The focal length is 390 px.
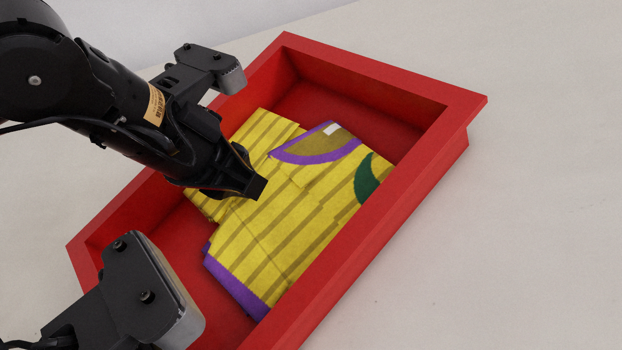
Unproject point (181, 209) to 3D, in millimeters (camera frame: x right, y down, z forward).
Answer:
(-162, 43, 484)

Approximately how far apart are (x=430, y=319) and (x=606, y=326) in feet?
0.369

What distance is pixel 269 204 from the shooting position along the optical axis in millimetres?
404

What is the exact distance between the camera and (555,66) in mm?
381

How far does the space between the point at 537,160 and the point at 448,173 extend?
0.073 meters

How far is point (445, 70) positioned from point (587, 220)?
0.713 feet

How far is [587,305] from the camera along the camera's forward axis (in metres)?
0.266

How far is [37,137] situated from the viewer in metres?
0.793

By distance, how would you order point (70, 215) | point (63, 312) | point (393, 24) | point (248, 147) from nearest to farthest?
1. point (63, 312)
2. point (248, 147)
3. point (393, 24)
4. point (70, 215)

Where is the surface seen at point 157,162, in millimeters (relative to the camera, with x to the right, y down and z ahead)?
(-121, -10, 304)

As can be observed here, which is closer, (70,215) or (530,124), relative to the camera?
(530,124)

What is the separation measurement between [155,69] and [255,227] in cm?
49.3

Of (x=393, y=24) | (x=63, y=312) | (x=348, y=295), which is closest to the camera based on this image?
(x=63, y=312)

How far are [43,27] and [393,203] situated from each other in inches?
9.82

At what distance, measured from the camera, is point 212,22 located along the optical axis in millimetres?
653

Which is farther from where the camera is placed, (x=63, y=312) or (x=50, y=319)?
(x=50, y=319)

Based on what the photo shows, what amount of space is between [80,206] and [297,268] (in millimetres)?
417

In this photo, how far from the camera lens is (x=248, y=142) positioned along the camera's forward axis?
474 mm

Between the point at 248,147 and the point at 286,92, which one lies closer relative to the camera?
the point at 248,147

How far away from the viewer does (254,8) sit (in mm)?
620

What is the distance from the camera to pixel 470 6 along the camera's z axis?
47.7cm

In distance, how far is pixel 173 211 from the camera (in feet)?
1.606

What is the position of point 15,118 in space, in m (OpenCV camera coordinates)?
(-0.169, -0.032, 0.221)
